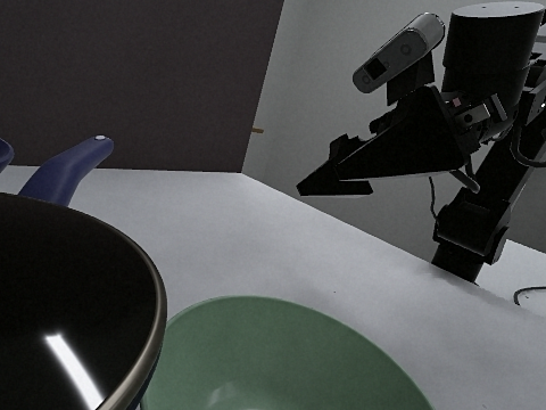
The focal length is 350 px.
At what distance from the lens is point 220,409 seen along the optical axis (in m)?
0.178

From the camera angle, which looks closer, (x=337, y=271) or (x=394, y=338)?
(x=394, y=338)

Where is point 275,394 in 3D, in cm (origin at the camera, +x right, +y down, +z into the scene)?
(0.1, 10.5, 19.6)

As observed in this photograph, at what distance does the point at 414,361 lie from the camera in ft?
0.949

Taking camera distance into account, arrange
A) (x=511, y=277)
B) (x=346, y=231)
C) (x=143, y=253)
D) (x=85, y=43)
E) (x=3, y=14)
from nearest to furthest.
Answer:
(x=143, y=253)
(x=3, y=14)
(x=85, y=43)
(x=346, y=231)
(x=511, y=277)

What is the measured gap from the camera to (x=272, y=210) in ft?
1.880

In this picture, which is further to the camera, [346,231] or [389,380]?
[346,231]

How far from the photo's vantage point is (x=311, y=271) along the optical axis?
0.393 meters

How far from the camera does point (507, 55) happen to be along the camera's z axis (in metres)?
0.284

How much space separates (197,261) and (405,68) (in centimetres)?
25.0

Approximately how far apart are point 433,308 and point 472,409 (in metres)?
0.146

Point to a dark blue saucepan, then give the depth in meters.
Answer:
(57,182), 0.204 meters

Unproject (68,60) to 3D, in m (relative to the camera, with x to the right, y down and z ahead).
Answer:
(-0.273, -0.192, 0.447)

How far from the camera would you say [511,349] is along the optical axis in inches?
14.01

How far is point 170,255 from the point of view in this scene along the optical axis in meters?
0.336

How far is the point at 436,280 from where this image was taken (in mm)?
475

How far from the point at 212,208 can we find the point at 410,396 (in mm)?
371

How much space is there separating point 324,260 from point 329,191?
0.146m
